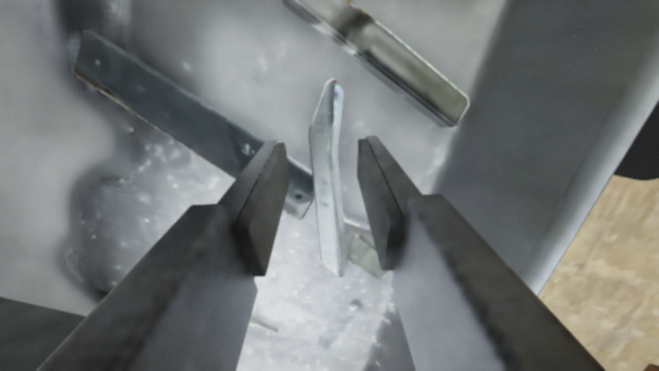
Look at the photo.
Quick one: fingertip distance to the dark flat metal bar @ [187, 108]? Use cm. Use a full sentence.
Right now, the dark flat metal bar @ [187, 108] is 7.2 cm from the gripper tips.
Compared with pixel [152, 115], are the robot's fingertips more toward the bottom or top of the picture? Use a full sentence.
The robot's fingertips are closer to the bottom edge than pixel [152, 115].
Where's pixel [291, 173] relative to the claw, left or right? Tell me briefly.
Pixel [291, 173] lies to the gripper's left.
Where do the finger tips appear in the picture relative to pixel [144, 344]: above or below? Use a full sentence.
In the picture, the finger tips are above pixel [144, 344].
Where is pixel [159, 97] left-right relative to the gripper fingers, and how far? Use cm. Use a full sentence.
Seen from the wrist camera, pixel [159, 97] is offset from the fingertips by 7.9 cm to the left.
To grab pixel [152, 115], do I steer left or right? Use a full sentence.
For alignment with pixel [152, 115], the direction of travel is left.
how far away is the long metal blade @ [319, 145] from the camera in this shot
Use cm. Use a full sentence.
The distance between the lens and the long metal blade @ [319, 145] is 9.4 cm.
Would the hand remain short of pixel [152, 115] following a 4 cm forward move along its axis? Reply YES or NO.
NO
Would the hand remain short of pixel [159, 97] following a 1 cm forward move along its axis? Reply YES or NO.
YES
